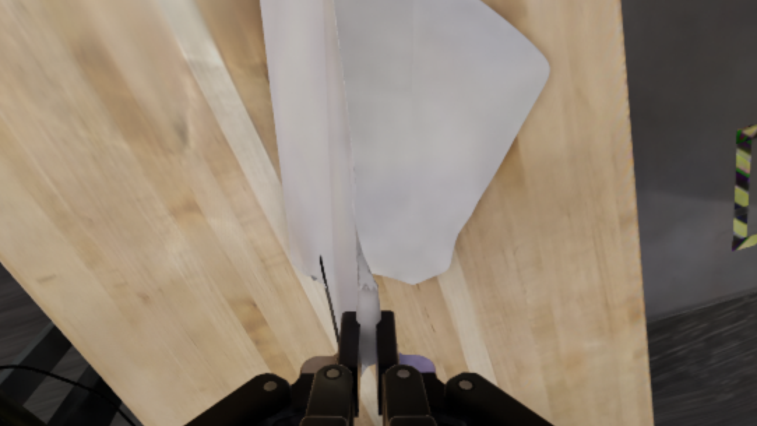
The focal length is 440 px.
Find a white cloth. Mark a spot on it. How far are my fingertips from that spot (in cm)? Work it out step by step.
Where the fingertips would meet: at (368, 332), depth ~ 18.2 cm
White cloth: at (433, 62), depth ~ 34.8 cm
Ahead = object depth - fingertip depth = 34.8 - 18.2 = 16.6 cm
Right of the fingertips ~ 5.1 cm
Down from the fingertips ~ -17.4 cm
Distance = sqrt(ahead**2 + right**2 + down**2) = sqrt(16.6**2 + 5.1**2 + (-17.4)**2) = 24.6 cm
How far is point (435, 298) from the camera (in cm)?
46.1
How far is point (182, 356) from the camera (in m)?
0.479
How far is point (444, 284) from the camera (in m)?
0.453
